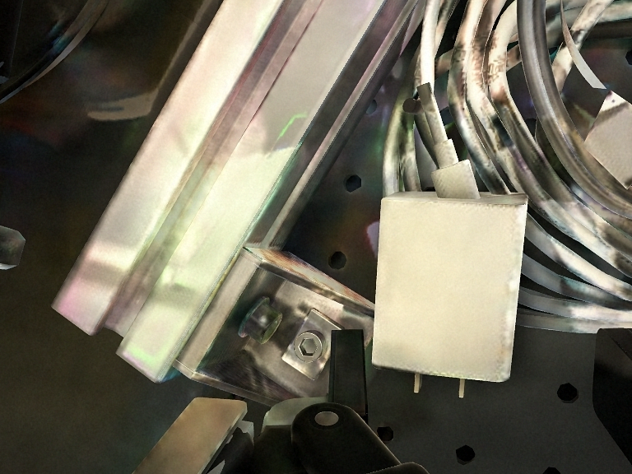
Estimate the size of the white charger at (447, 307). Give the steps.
Real size ≈ 4.7 cm
Endpoints: (444, 375), (454, 198)
Apparent size = √((454 − 444)² + (375 − 198)²) = 177 px
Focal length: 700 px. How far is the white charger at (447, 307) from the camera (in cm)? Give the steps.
Depth = focal length × real size ÷ apparent size = 700 × 4.7 ÷ 177 = 18.6 cm
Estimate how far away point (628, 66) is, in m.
0.202
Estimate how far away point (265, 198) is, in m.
0.184
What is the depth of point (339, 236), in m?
0.222
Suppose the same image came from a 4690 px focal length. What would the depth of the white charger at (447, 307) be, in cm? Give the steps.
Depth = focal length × real size ÷ apparent size = 4690 × 4.7 ÷ 177 = 124.5 cm
